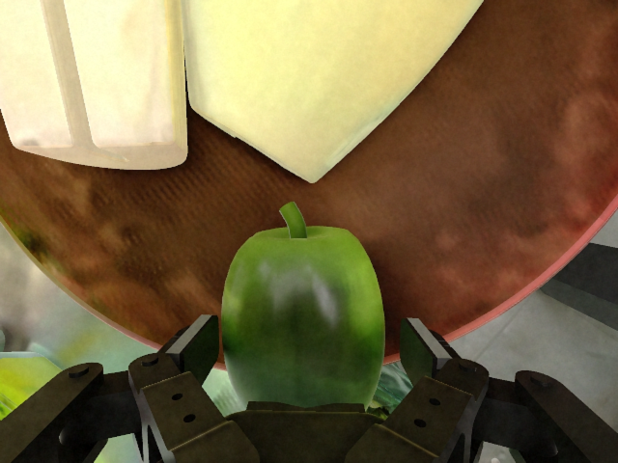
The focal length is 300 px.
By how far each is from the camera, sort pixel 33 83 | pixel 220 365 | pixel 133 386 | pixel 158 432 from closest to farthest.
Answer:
pixel 158 432, pixel 133 386, pixel 33 83, pixel 220 365

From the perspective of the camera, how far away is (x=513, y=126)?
0.171 metres

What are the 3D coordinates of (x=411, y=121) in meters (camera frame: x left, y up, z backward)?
(-0.061, 0.066, -0.177)

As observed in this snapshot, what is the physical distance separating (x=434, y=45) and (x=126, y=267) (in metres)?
0.237

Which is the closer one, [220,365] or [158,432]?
[158,432]

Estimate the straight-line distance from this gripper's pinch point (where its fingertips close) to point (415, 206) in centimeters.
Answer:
9.8

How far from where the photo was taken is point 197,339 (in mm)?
115

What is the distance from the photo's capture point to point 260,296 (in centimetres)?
12.1

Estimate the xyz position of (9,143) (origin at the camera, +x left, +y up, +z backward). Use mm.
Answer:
(215, 63, -214)

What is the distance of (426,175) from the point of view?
0.180 m

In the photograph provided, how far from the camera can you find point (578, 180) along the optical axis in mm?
170

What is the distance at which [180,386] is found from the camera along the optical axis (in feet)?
0.249

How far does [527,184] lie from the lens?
17.3cm

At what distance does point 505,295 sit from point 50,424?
213mm

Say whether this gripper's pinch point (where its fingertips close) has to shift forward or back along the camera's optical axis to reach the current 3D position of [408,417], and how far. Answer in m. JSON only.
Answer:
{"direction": "back", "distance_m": 0.080}

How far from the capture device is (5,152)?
216 mm

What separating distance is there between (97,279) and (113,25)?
16.7 centimetres

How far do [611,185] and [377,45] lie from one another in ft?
0.507

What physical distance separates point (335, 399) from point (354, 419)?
55 mm

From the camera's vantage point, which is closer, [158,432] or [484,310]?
[158,432]

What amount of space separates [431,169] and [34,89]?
21.5 cm

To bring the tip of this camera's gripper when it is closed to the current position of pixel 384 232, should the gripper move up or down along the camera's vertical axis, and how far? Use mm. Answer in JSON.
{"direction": "up", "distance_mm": 48}

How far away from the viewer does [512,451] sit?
9.0cm

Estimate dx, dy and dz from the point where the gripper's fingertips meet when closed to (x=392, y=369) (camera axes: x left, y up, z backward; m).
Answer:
(-0.205, -0.293, -0.591)

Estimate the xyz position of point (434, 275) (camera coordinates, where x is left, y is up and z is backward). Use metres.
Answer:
(-0.078, -0.027, -0.187)

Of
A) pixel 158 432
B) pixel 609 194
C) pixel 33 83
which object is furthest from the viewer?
pixel 609 194

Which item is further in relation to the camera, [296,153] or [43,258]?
[43,258]
